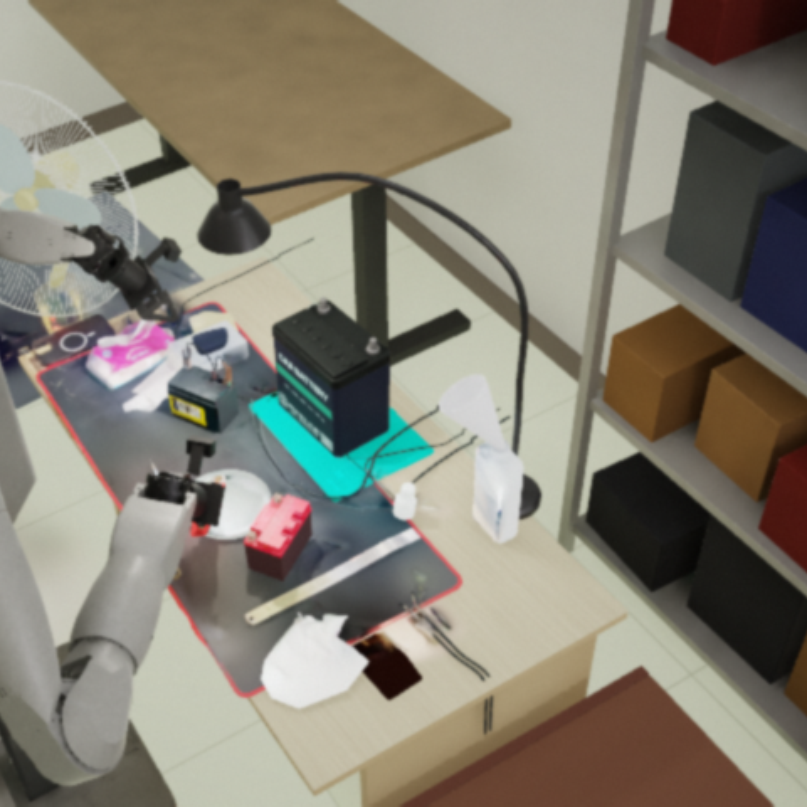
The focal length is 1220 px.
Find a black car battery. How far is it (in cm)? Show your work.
Pixel: (353, 404)
Edges: (278, 321), (388, 430)
Size in the image = sqrt((388 - 278)**2 + (430 - 321)**2) = 155 px
Actual size ~ 28.6 cm
Distance from the camera = focal length * actual size / size in the image = 1220 * 28.6 / 155 = 225.1 cm
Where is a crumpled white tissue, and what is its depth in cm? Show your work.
Pixel: (318, 663)
Edges: (260, 678), (344, 641)
Size in the image = sqrt((344 - 260)**2 + (678 - 641)**2) = 92 px
Actual size ~ 14.3 cm
Distance from the camera = focal length * actual size / size in the image = 1220 * 14.3 / 92 = 189.6 cm
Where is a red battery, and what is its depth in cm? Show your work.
Pixel: (290, 538)
Edges: (255, 571), (300, 499)
Size in the image = sqrt((300 - 255)**2 + (571 - 499)**2) = 85 px
Actual size ~ 14.1 cm
Distance from the camera = focal length * actual size / size in the image = 1220 * 14.1 / 85 = 202.4 cm
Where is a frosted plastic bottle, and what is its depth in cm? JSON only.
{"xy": [493, 483], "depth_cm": 195.2}
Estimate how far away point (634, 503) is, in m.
2.74
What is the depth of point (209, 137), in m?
3.16
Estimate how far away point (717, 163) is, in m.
2.09
